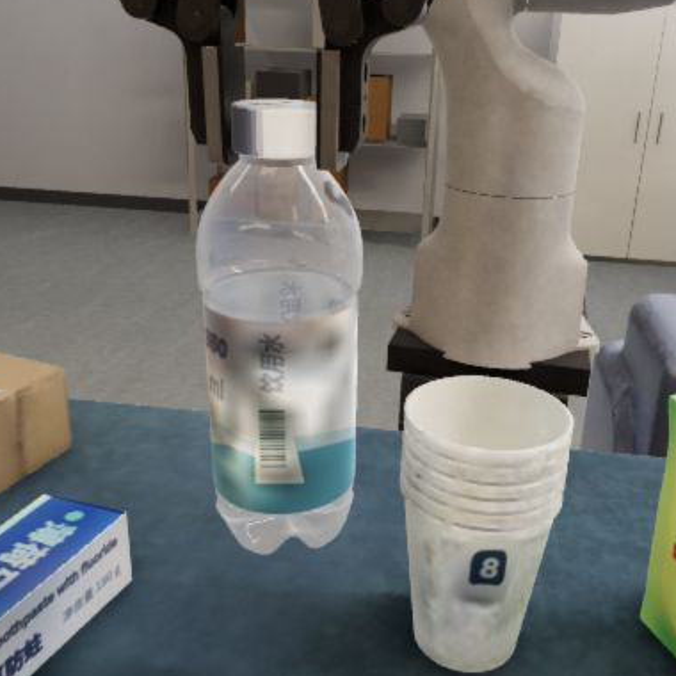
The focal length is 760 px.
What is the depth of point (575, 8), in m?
0.58
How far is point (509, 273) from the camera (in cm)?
61.9
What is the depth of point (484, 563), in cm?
32.1
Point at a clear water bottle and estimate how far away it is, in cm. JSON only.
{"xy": [274, 381], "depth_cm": 25.7}
